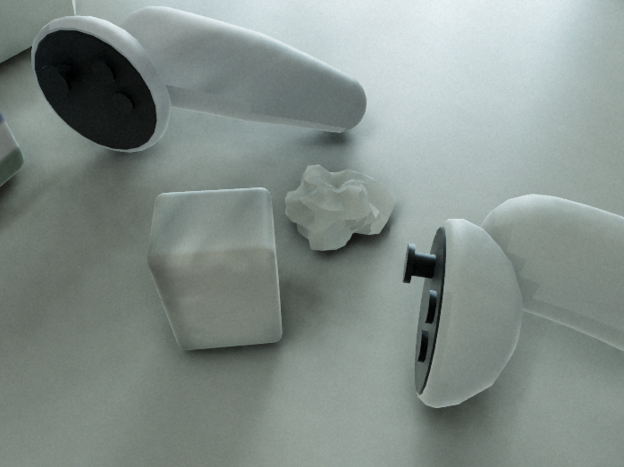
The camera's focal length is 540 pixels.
the white block - width = 1.3 inches
dist the white hand controller located at (138, 87) to the white block located at (187, 266) = 4.1 inches
the paper ball grasp width = 1.5 inches
viewer distance to the white hand controller located at (138, 87) = 8.3 inches
the white block depth (from camera) = 5.7 inches
